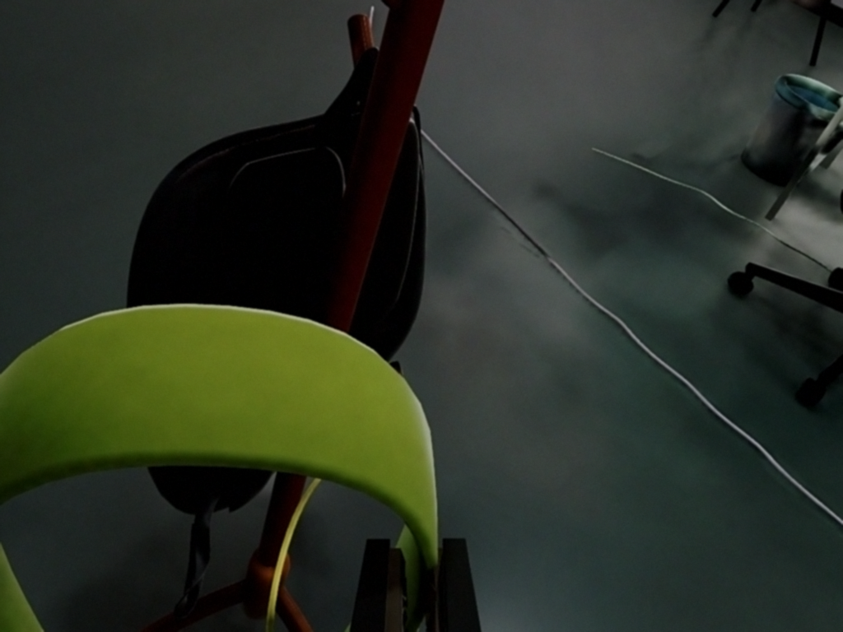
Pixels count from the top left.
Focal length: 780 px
Is the red-brown wooden coat rack near (x=399, y=86) less than 78 cm away from the gripper tips or not? Format: JSON
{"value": true}
